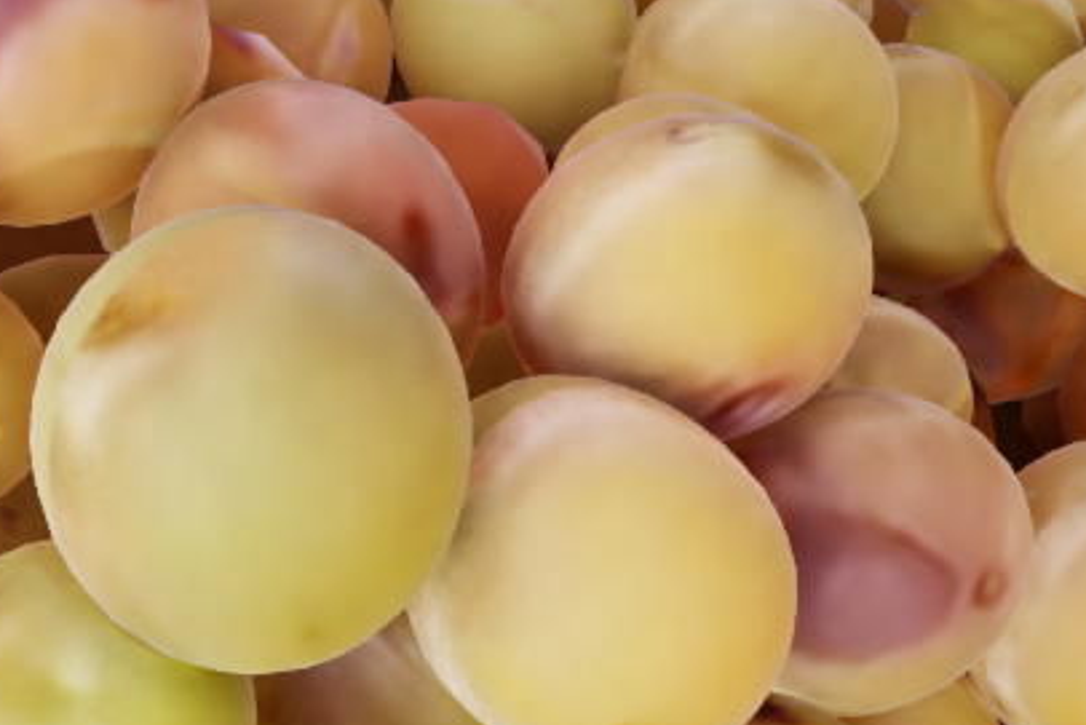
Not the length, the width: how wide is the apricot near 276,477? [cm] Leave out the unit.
4.3
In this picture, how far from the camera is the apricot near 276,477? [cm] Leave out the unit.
17.7
